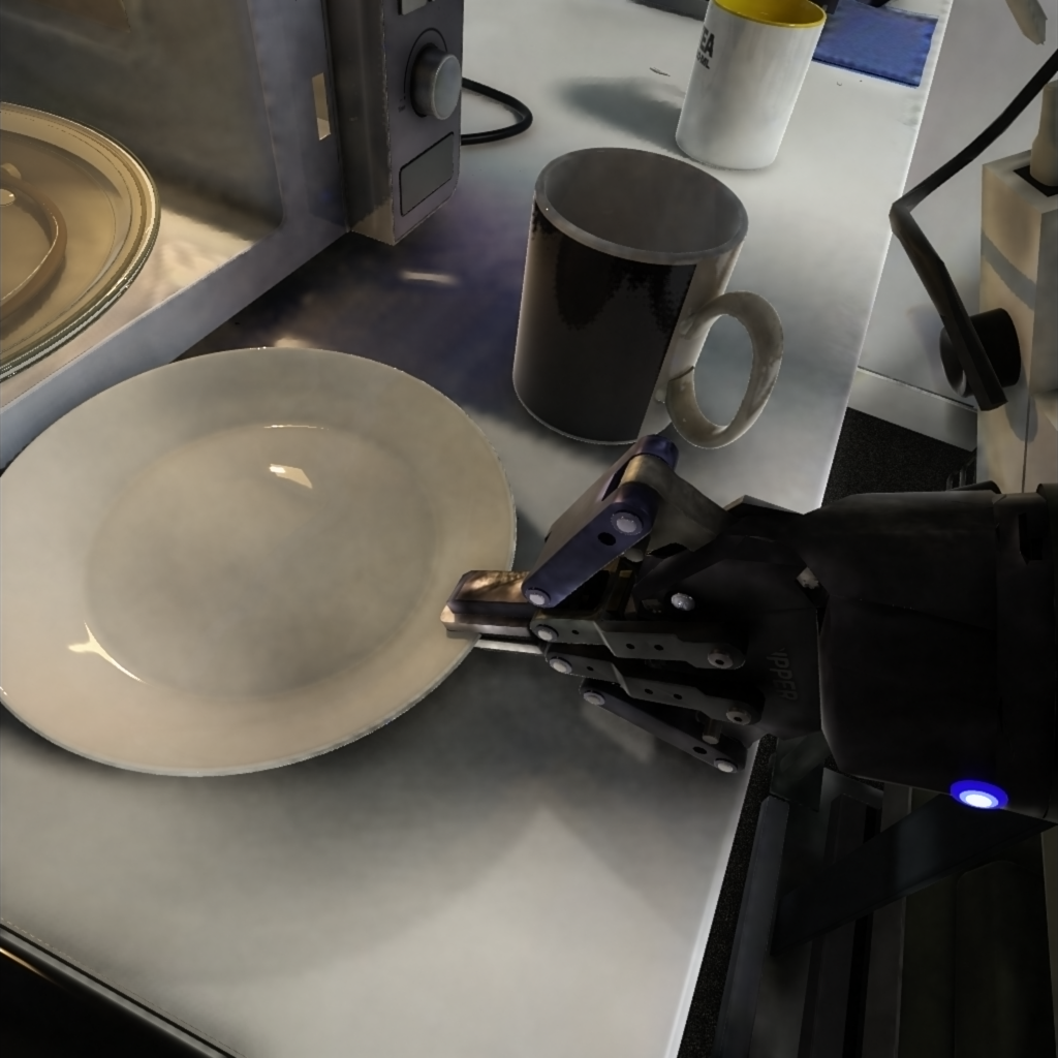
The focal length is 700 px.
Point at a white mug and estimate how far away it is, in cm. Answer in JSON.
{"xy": [726, 99], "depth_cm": 50.5}
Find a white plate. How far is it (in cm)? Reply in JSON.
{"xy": [151, 562], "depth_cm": 25.9}
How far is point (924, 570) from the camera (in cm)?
14.8
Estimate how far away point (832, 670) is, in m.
0.151
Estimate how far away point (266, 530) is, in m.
0.271
